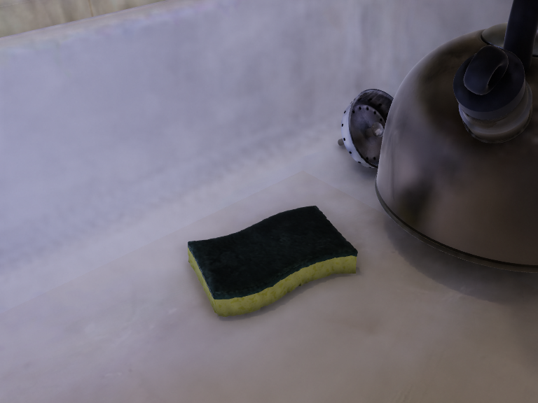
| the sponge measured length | 4.5 inches. |
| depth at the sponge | 16.0 inches. |
